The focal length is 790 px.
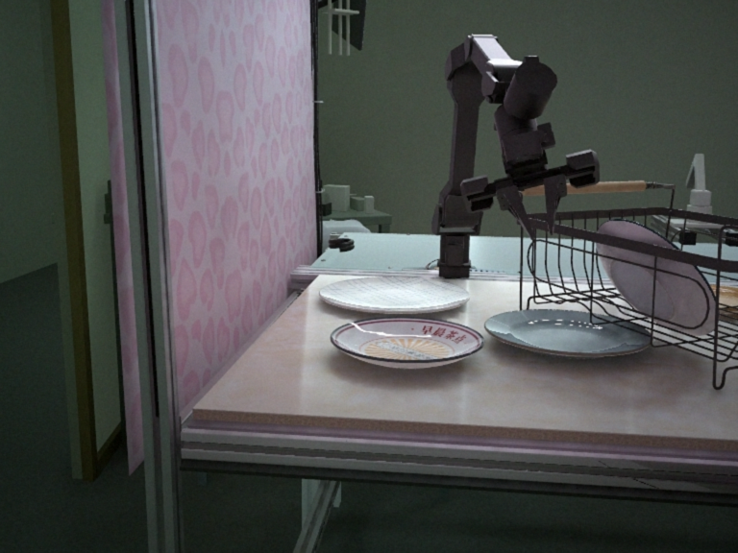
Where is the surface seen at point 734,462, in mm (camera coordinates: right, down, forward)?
(351, 179, 757)

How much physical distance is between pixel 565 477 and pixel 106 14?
0.622 m

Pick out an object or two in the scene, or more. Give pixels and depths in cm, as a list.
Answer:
- white plate [378, 348]: 103.7 cm
- black wire dish rack [650, 250]: 97.4 cm

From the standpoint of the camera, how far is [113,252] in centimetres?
240.4

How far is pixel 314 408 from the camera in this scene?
2.781ft

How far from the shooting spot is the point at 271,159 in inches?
55.44

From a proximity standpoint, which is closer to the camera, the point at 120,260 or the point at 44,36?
the point at 120,260

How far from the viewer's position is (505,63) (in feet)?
3.797

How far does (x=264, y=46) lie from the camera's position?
1.346 m

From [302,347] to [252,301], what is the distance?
0.843ft

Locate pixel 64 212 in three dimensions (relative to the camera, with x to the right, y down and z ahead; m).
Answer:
(-0.828, -0.174, 2.146)

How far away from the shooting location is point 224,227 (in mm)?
1141

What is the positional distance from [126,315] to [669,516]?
1.828 metres

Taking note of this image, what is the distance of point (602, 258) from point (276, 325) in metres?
0.478

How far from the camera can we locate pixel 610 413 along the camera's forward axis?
84.5cm

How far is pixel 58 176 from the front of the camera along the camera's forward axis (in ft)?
7.021

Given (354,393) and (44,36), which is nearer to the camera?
(354,393)

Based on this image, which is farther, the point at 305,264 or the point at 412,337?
the point at 305,264
